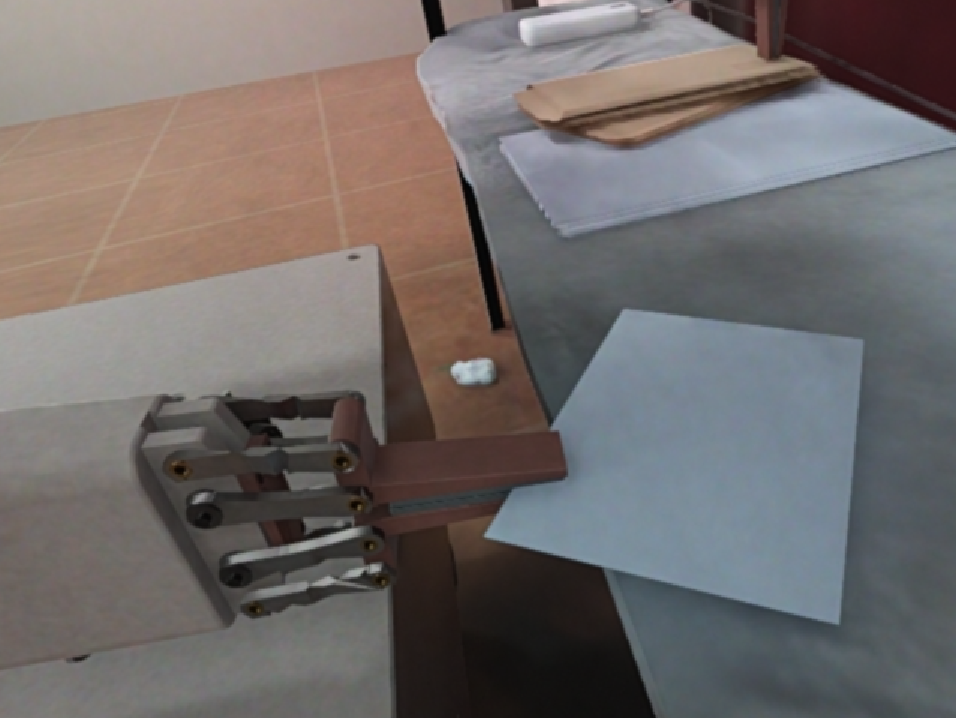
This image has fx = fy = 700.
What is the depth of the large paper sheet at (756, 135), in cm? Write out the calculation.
Physical span ≈ 29.7 cm
Opposite edges: (527, 181), (888, 109)
Span in the image = √((888 - 527)² + (181 - 109)²) = 368 px
Distance = focal length · physical span / span in the image = 700 · 29.7 / 368 = 56.5 cm
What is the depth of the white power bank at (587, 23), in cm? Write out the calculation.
Physical span ≈ 17.9 cm
Opposite edges: (521, 35), (654, 11)
Span in the image = √((654 - 521)² + (35 - 11)²) = 135 px
Distance = focal length · physical span / span in the image = 700 · 17.9 / 135 = 92.8 cm
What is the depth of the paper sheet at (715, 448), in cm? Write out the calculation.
Physical span ≈ 10.6 cm
Opposite edges: (560, 410), (850, 482)
Span in the image = √((850 - 560)² + (482 - 410)²) = 299 px
Distance = focal length · physical span / span in the image = 700 · 10.6 / 299 = 24.8 cm
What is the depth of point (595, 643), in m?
0.728
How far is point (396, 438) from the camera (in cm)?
41.7
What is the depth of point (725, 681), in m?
0.206
